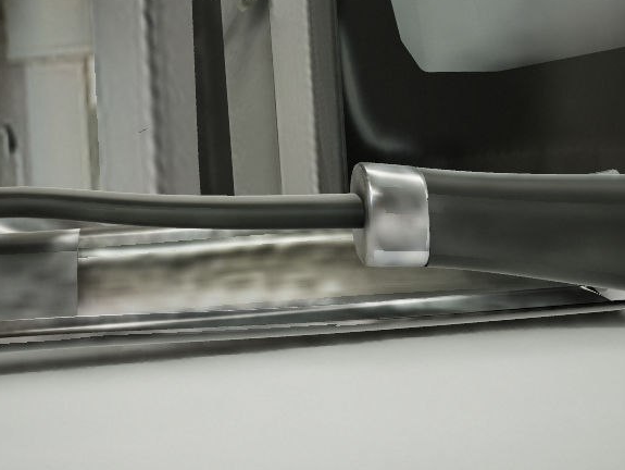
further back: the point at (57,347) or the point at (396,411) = the point at (57,347)
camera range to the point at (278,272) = 0.310 metres
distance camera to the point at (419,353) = 0.268 metres
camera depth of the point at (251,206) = 0.278 metres
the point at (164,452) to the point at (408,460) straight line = 0.036 metres
